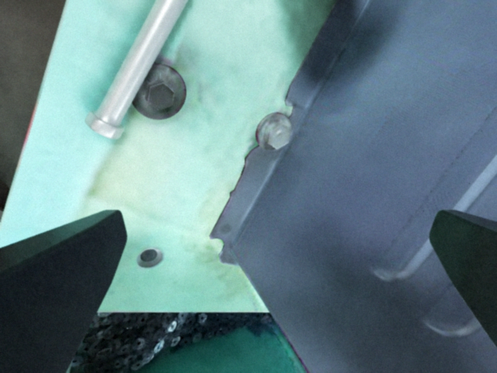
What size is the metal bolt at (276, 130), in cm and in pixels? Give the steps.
Actual span: about 2.4 cm
Edge pixels: (255, 130), (291, 130)
Span in the image = 291 - 255 = 36 px
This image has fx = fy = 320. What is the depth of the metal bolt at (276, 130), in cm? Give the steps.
Depth = focal length * actual span / span in the image = 320 * 2.4 / 36 = 21.3 cm
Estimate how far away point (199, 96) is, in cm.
19.2
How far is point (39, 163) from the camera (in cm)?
17.4
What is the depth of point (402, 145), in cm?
16.7
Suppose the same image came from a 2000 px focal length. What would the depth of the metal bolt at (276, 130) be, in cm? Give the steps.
Depth = focal length * actual span / span in the image = 2000 * 2.4 / 36 = 133.3 cm
